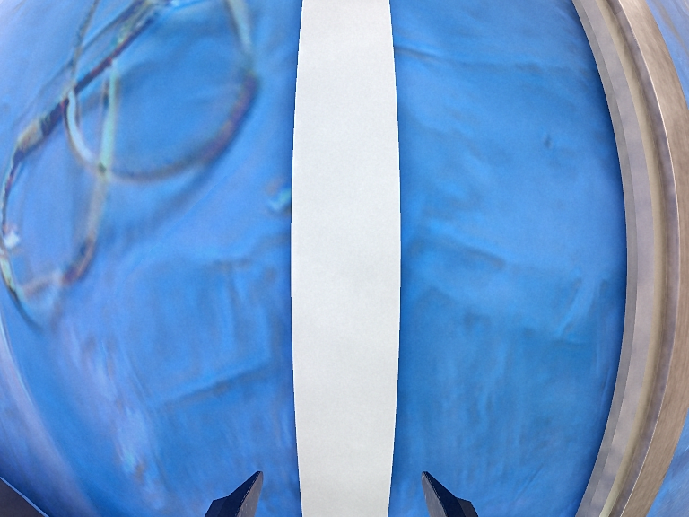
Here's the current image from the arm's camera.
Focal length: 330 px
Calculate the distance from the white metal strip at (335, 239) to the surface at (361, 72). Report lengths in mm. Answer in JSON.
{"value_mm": 79}
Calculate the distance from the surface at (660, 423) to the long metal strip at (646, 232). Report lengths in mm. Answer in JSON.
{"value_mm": 108}
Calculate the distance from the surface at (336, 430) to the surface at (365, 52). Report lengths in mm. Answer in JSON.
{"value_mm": 178}
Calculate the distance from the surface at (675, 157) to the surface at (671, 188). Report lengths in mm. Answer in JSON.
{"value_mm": 18}
